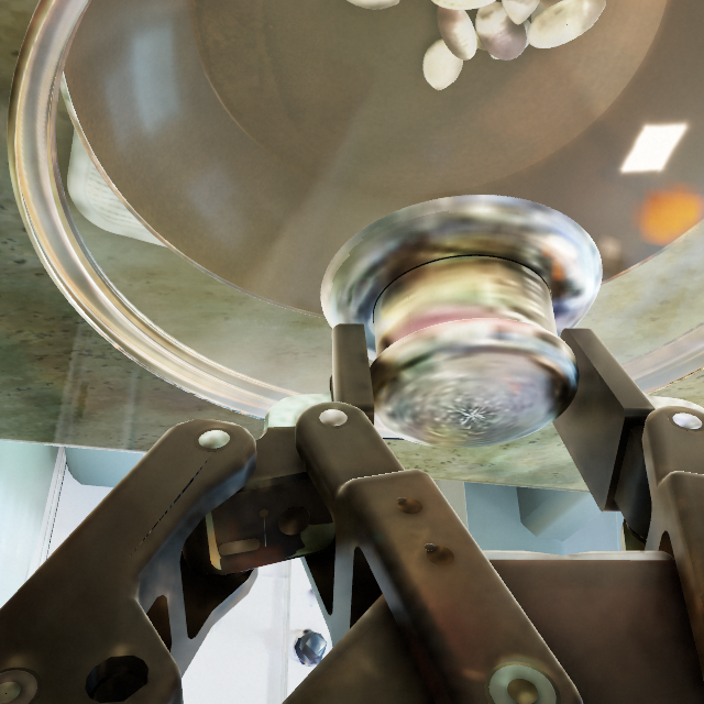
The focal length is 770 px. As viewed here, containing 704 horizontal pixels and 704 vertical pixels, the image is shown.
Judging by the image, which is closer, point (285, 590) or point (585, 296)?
point (585, 296)

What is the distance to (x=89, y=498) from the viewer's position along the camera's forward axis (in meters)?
1.67

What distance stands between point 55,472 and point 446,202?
66.54 inches

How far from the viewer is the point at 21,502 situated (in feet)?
4.46

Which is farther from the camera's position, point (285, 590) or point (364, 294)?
point (285, 590)

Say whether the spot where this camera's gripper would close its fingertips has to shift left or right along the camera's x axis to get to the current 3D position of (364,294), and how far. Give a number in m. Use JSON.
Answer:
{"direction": "left", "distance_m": 0.021}

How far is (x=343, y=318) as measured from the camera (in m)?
0.17

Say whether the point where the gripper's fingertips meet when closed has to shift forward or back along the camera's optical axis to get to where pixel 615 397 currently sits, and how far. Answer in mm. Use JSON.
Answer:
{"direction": "back", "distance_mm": 34}

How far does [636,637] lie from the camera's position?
0.09 m

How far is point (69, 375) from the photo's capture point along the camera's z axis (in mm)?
411

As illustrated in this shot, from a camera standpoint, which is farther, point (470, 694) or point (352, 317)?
point (352, 317)

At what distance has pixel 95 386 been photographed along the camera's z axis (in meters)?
0.42

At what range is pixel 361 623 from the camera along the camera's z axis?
89 mm

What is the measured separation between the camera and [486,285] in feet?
0.49

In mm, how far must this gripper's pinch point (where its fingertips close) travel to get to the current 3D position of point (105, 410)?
320

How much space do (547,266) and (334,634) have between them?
0.08 metres

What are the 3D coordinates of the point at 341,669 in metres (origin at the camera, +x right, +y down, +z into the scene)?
(-0.001, 0.033, 0.080)

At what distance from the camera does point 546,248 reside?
15.1cm

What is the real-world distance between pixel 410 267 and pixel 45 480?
159.0cm

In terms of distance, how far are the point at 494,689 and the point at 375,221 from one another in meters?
0.10

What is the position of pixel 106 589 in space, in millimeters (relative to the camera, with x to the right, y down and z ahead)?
(-27, 26, 86)

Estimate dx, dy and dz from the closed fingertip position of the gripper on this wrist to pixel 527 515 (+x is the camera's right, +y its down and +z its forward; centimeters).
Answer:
(41.9, 41.0, 178.4)

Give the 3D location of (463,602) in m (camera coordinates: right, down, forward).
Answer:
(0.012, 0.026, 0.080)

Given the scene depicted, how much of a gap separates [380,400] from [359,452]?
41mm

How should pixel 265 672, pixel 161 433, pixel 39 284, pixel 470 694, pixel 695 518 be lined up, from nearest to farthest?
pixel 470 694 → pixel 695 518 → pixel 39 284 → pixel 161 433 → pixel 265 672

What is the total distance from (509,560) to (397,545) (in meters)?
0.02

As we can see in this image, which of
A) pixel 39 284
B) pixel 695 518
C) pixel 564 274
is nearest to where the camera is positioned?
pixel 695 518
